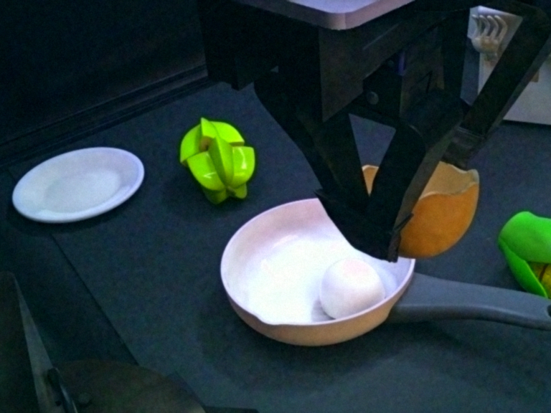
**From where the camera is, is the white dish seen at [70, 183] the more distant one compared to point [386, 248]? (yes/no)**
Yes

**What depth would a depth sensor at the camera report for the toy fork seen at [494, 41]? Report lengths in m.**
0.559

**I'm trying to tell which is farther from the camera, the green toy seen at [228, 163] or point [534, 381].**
green toy seen at [228, 163]

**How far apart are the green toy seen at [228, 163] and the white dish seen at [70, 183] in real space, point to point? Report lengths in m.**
0.143

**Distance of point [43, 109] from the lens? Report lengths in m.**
0.681

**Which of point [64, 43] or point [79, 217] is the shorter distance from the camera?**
point [79, 217]

